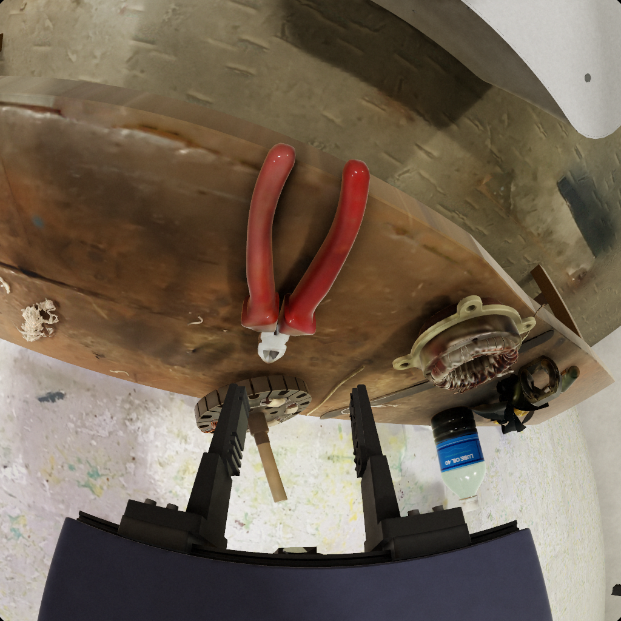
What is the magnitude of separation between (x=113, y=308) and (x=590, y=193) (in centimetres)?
115.3

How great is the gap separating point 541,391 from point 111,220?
57.0 centimetres

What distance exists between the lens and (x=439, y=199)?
66.6cm

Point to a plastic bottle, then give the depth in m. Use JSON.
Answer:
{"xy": [453, 427], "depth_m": 0.426}

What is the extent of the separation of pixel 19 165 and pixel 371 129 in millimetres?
594

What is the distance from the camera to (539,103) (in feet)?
0.830

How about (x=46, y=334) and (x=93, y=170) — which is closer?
(x=93, y=170)

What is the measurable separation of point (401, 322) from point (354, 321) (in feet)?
0.135

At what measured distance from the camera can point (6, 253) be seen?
0.151 m

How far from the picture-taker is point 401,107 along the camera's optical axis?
488 mm

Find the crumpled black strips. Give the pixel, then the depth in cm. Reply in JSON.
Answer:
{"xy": [508, 401], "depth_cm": 36.6}

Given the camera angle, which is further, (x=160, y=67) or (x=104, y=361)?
(x=160, y=67)

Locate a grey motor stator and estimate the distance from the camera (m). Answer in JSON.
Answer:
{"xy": [279, 395], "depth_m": 0.287}

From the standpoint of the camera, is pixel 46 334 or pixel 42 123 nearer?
pixel 42 123

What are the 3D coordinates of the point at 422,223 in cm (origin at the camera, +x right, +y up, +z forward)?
(6.6, 5.1, 16.4)

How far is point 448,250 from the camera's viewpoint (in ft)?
0.593

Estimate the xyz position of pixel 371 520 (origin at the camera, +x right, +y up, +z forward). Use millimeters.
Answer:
(20, -70, 82)

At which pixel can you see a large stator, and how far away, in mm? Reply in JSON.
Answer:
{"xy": [450, 342], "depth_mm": 210}

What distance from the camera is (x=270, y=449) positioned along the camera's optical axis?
0.950 feet

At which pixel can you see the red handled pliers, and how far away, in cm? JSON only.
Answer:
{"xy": [263, 304], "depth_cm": 18.2}

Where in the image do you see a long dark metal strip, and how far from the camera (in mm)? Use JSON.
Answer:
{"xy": [384, 398], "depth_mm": 377}

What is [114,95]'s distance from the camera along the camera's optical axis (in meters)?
0.102

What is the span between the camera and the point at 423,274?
0.652ft
